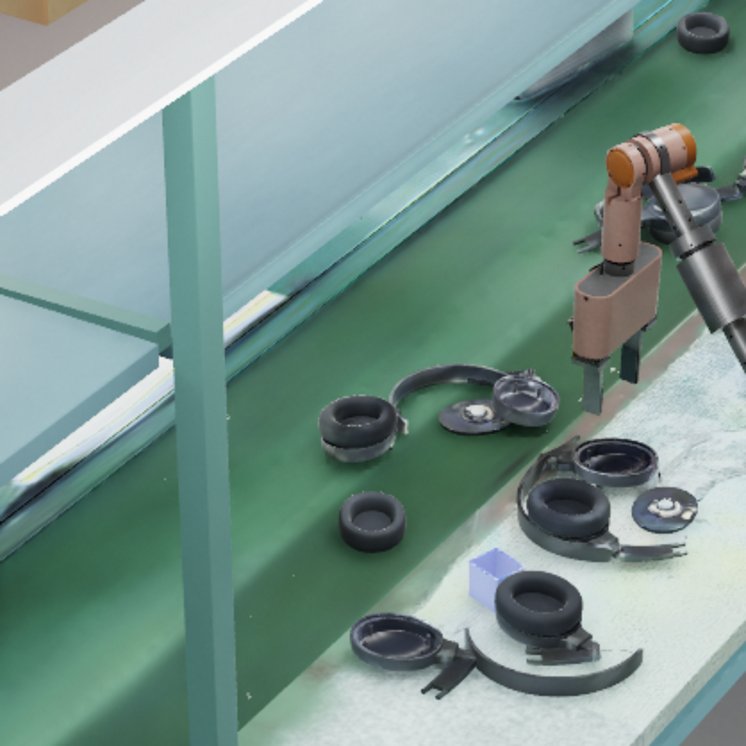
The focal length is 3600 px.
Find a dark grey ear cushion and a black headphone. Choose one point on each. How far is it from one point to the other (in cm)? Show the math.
Dark grey ear cushion: pixel (695, 25), depth ≈ 545.3 cm
Black headphone: pixel (555, 529), depth ≈ 421.0 cm
Offset across the image ≈ 74.6 cm
Depth offset = 545.3 − 421.0 = 124.3 cm
Total distance = √(offset across the image² + depth offset²) = √(74.6² + 124.3²) = 145.0 cm
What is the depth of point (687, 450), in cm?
444.1
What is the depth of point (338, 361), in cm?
459.4
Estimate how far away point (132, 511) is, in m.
4.283
